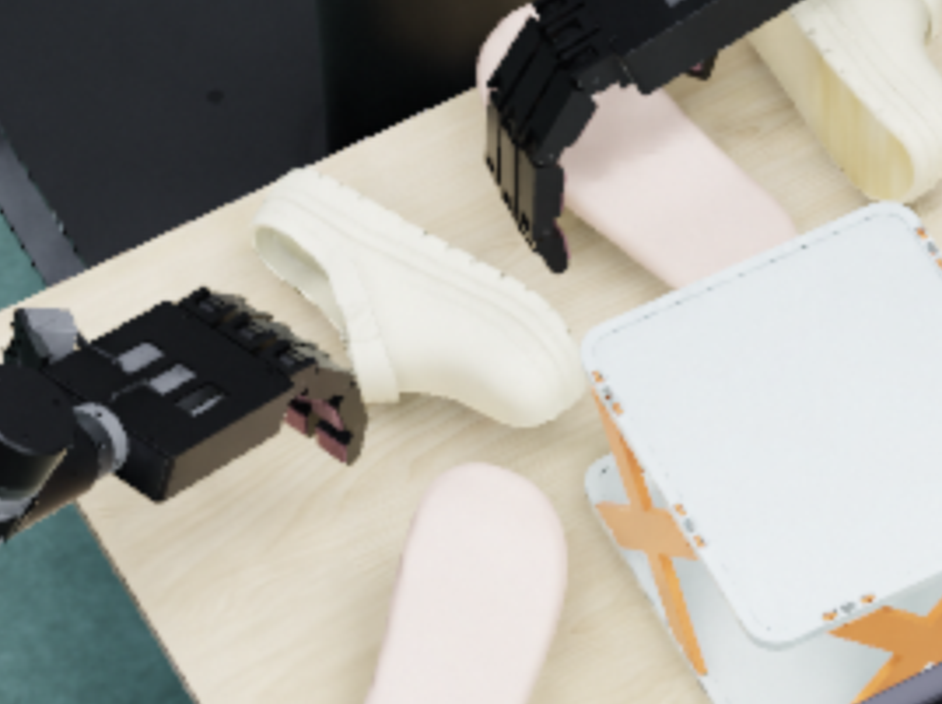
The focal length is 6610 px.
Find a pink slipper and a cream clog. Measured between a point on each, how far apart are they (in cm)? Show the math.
Pink slipper: pixel (502, 611), depth ≈ 420.2 cm
Cream clog: pixel (362, 257), depth ≈ 436.0 cm
Offset across the image ≈ 23.6 cm
Depth offset = 436.0 - 420.2 = 15.8 cm
Straight-line distance = sqrt(offset across the image^2 + depth offset^2) = sqrt(23.6^2 + 15.8^2) = 28.4 cm
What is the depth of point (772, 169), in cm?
448.9
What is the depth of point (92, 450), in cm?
402.1
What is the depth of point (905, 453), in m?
4.152
